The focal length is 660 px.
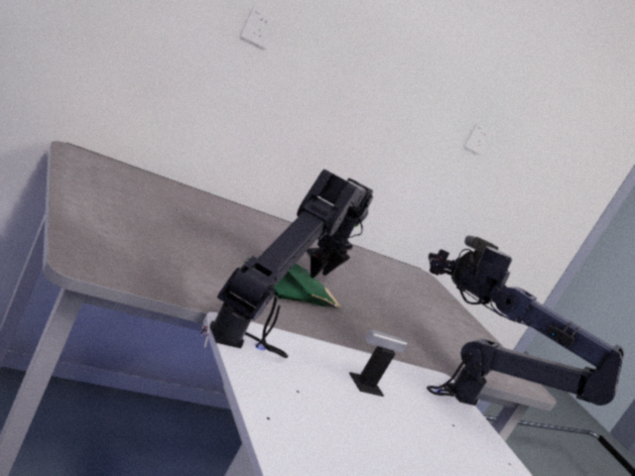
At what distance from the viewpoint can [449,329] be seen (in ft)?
6.391

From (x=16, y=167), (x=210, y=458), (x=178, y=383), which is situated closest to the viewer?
(x=16, y=167)

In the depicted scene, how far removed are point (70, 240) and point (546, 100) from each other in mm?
1696

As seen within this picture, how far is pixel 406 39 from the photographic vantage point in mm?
2027

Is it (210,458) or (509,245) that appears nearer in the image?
(210,458)

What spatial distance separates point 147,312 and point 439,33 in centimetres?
129.5

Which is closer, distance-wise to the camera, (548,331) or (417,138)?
(548,331)

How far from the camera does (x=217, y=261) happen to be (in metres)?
1.571

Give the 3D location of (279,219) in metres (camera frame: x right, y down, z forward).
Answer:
(-0.124, -0.060, 2.137)

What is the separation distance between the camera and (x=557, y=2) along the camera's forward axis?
214.5 centimetres

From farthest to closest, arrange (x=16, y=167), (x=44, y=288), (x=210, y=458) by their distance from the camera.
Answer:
1. (x=210, y=458)
2. (x=44, y=288)
3. (x=16, y=167)

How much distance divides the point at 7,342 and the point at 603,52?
2.157 m

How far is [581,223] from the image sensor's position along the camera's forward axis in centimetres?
261.6

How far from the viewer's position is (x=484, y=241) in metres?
1.531

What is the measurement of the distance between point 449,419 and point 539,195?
1.350 m

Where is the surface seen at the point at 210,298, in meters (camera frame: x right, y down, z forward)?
(-0.221, 0.127, 1.369)

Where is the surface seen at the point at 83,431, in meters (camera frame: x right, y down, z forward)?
(-0.696, 0.578, 1.963)

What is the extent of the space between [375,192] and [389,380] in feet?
3.100

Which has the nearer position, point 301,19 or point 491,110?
point 301,19

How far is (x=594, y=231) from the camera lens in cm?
265.1

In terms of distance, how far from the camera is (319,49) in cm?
195.0

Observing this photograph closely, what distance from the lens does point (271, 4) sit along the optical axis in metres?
1.848

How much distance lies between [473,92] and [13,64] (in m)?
1.392
